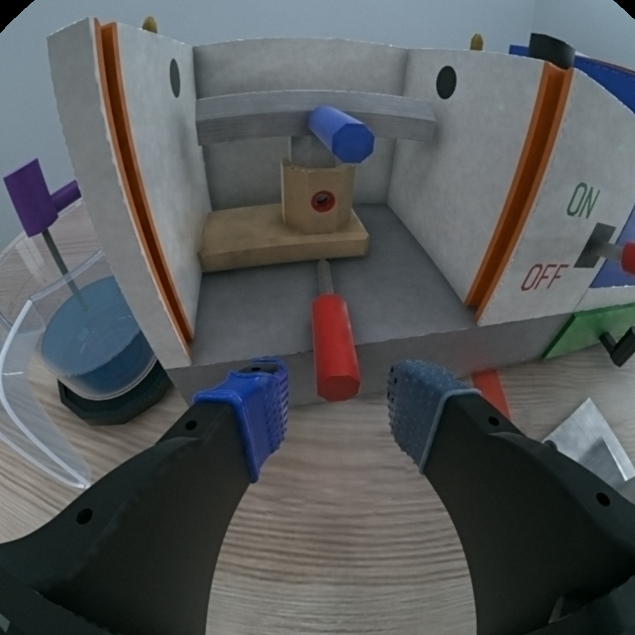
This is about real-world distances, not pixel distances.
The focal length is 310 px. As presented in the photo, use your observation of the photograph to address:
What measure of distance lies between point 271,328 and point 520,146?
12.6 centimetres

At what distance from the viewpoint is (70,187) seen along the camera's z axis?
0.105 m

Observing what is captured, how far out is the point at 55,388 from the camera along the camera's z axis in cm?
15.4

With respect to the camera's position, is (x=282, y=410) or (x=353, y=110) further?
(x=353, y=110)

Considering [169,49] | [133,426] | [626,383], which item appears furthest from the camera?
[626,383]

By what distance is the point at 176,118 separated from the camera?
0.348ft

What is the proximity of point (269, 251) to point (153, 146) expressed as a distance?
8.0 cm

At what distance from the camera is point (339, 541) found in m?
0.109

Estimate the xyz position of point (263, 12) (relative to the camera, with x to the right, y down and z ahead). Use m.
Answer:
(-0.283, -1.580, 1.006)

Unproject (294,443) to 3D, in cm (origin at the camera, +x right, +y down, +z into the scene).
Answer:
(-1.2, 6.3, 14.3)

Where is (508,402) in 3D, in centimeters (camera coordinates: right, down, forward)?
(11.8, 5.1, 15.9)

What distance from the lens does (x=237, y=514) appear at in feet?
0.382

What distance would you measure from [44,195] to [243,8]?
1773mm

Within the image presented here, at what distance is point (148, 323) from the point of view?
9.4cm

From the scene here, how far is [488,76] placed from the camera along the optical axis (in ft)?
0.288

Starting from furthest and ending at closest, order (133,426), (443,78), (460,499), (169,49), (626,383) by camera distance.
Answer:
1. (626,383)
2. (133,426)
3. (443,78)
4. (169,49)
5. (460,499)

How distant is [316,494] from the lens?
0.125 meters

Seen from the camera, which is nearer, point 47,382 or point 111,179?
point 111,179

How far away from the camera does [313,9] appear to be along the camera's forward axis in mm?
1049

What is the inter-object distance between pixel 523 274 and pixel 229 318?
132 mm

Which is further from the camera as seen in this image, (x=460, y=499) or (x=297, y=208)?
(x=297, y=208)

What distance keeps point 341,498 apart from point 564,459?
0.367 feet

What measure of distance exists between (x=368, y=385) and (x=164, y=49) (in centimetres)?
18.1
